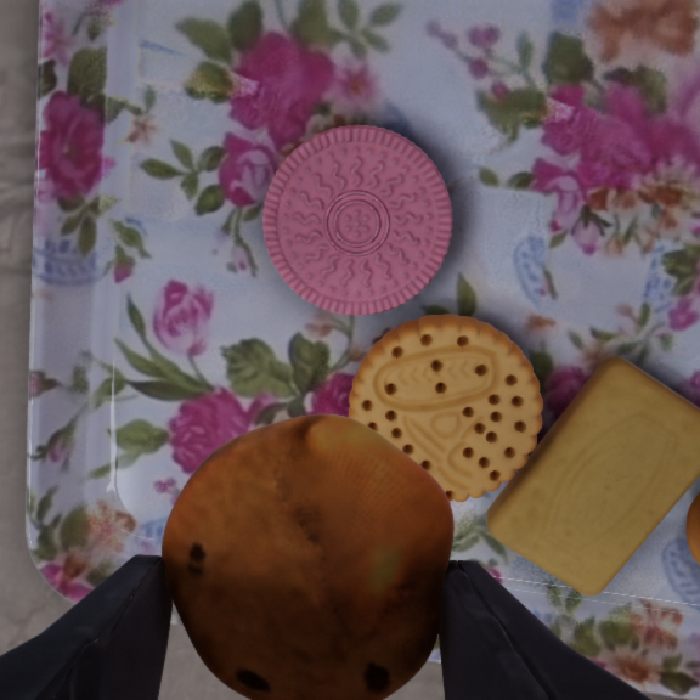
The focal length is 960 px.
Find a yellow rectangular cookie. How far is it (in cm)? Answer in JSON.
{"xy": [613, 459], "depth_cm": 24.0}
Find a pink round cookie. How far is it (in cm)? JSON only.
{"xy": [346, 223], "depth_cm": 23.0}
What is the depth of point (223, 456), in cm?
14.2
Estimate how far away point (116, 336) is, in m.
0.25
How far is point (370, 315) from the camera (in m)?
0.24
